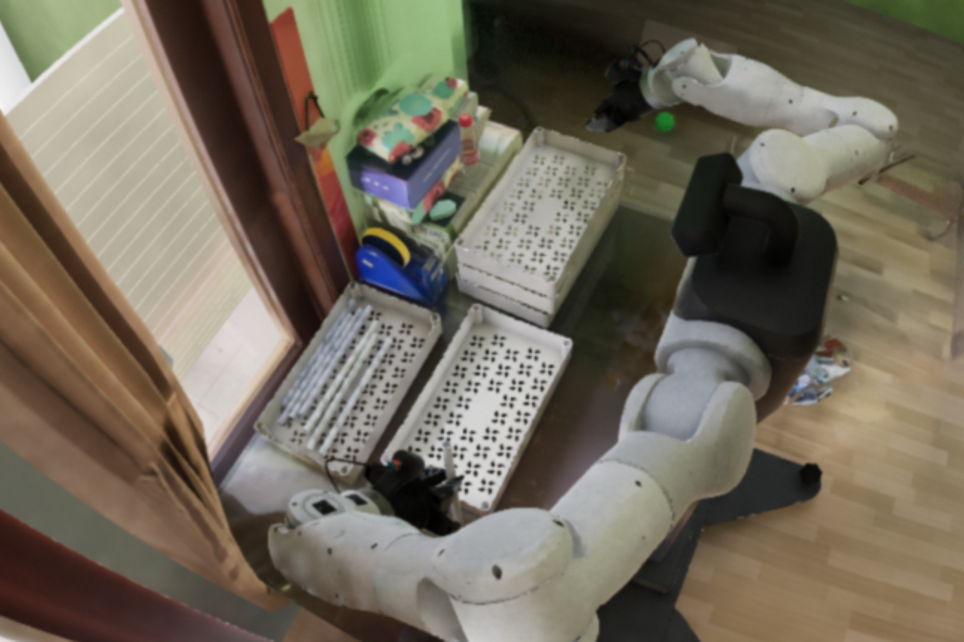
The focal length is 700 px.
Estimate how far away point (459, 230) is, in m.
1.355
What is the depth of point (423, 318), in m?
1.320
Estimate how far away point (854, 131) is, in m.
0.995
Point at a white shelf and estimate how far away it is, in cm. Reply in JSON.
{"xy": [484, 319], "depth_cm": 132.9}
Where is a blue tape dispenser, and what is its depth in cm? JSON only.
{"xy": [419, 274], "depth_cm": 137.9}
